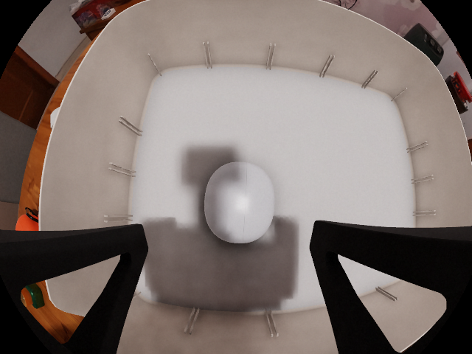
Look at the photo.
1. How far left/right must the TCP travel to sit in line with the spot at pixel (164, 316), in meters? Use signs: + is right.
-0.053
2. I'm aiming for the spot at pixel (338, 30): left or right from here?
right
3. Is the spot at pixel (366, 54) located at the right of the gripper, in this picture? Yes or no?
yes
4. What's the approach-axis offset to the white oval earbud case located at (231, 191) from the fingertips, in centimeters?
4.4
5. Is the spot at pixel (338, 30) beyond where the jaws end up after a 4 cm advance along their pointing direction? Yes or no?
yes
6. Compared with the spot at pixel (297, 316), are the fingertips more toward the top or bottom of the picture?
top
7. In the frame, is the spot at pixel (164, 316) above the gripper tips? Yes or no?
no
